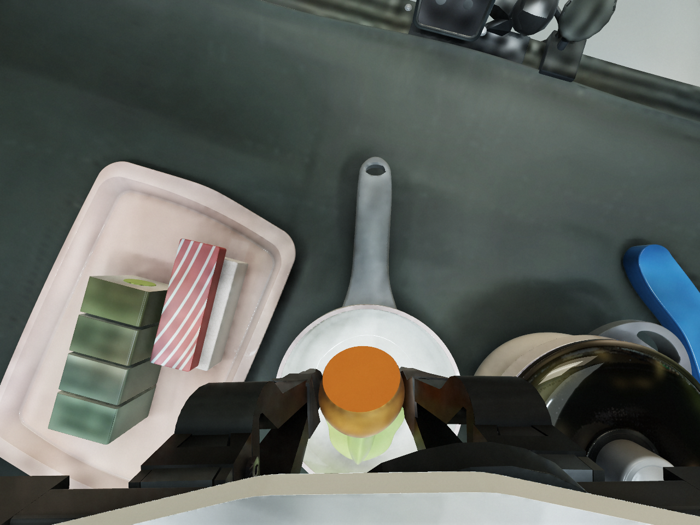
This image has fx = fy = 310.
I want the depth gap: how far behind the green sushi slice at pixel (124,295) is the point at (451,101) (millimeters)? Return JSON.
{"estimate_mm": 40}
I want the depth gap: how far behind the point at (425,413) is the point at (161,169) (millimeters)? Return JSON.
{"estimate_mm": 101}
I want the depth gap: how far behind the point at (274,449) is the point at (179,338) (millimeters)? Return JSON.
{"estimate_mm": 75}
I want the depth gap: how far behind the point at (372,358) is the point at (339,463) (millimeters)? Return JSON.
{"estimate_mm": 66}
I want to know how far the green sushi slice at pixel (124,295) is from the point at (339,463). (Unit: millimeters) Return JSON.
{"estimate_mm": 170}
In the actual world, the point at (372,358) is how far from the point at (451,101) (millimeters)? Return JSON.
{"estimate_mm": 191}
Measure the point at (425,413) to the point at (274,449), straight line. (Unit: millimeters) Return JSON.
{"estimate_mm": 60}
